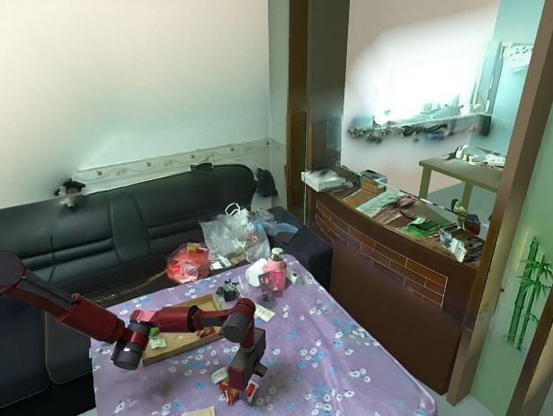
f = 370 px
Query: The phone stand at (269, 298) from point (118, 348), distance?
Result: The distance is about 0.668m.
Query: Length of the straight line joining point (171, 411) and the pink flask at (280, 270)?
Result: My estimate is 0.627m.
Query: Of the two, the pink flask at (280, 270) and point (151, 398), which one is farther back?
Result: The pink flask at (280, 270) lies farther out.
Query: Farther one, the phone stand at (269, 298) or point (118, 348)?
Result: The phone stand at (269, 298), I'd say.
